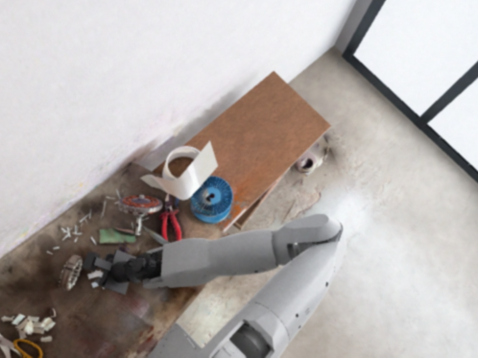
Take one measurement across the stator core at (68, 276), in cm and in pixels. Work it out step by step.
Real size ≈ 9.2 cm
Endpoints: (65, 289), (76, 255)
Apparent size = √((76 − 65)² + (289 − 255)²) = 36 px
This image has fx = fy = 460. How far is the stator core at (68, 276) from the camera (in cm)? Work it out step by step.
Distance = focal length × real size / apparent size = 460 × 9.2 / 36 = 117.6 cm
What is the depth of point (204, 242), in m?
1.127
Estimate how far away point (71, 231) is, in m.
1.357
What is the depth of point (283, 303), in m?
0.889
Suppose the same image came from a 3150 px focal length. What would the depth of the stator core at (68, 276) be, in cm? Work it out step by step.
Distance = focal length × real size / apparent size = 3150 × 9.2 / 36 = 805.0 cm
